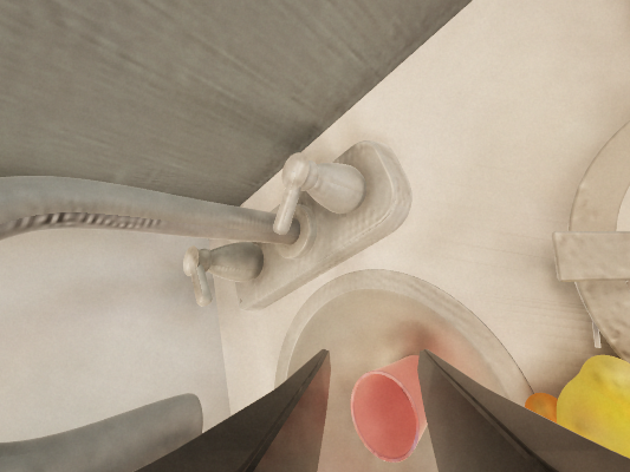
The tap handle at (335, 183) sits 14.0 cm from the camera.
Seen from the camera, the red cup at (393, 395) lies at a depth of 19.6 cm.
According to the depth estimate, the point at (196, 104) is 16.8 cm from the camera.
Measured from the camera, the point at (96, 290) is 22.6 cm away.
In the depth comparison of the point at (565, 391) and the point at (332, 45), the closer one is the point at (565, 391).
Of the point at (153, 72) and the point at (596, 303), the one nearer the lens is the point at (596, 303).
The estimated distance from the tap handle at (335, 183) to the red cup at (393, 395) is 15.3 cm.
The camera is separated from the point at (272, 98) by 17.3 cm.
